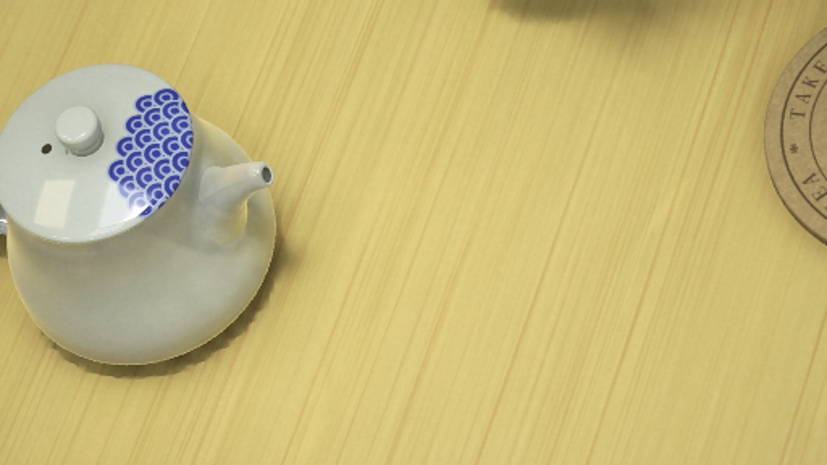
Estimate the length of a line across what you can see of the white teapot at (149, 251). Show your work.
Physical size: about 8.4 cm
Edge pixels: (27, 312), (269, 192)
Apparent size = sqrt((269 - 27)^2 + (312 - 192)^2) = 270 px
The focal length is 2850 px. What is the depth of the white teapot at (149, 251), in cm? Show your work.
Depth = focal length * physical size / apparent size = 2850 * 8.4 / 270 = 88.7 cm
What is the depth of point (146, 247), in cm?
85.3
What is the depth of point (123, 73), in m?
0.87
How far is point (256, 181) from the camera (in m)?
0.85
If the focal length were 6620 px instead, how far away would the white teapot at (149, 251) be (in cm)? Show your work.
Depth = focal length * physical size / apparent size = 6620 * 8.4 / 270 = 206.0 cm
